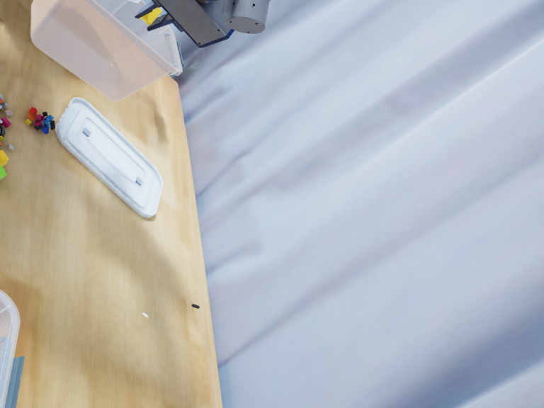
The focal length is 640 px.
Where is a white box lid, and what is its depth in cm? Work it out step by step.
Location: (80, 136)
Edges: (63, 112), (158, 203)
Span in pixels = √((158 − 63)² + (203 − 112)²) = 132 px
Real span ≈ 25.5 cm
Distance from the camera = focal length × real span ÷ span in pixels = 640 × 25.5 ÷ 132 = 123.6 cm
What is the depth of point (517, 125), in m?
0.986
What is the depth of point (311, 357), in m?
1.051
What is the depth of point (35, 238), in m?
0.956
